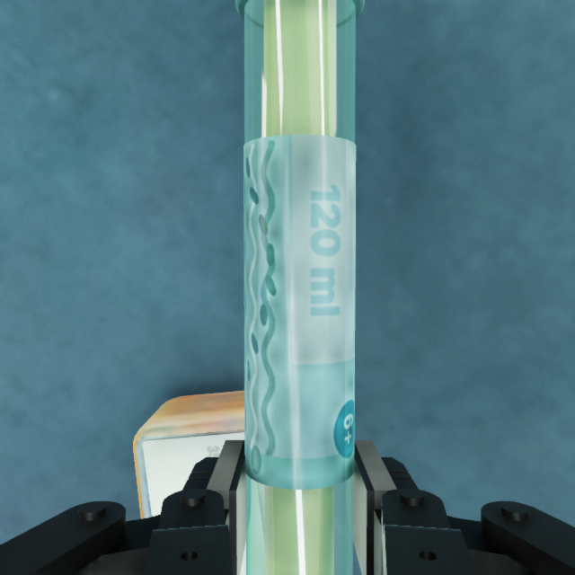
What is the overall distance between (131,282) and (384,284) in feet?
0.391

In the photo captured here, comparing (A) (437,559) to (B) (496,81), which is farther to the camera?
(B) (496,81)

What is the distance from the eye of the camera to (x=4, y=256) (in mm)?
259

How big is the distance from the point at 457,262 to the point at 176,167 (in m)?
0.138

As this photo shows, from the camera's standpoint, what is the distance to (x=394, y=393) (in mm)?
259

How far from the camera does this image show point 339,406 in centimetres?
12.9

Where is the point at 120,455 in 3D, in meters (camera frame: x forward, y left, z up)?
(0.263, 0.080, -0.080)

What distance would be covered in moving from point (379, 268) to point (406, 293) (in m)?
0.017

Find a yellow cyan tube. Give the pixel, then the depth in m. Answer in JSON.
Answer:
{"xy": [303, 483], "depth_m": 0.127}

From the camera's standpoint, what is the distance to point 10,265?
0.259m

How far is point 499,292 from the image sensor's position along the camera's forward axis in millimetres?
256

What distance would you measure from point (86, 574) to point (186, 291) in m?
0.168

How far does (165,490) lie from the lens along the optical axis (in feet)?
0.660

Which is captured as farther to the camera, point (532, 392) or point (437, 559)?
point (532, 392)

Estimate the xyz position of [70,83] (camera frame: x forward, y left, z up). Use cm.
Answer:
(25.4, 10.1, 9.5)

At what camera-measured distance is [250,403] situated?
0.133m

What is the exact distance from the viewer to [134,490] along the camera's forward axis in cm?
26.4

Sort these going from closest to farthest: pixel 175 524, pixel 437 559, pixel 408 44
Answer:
pixel 437 559 < pixel 175 524 < pixel 408 44
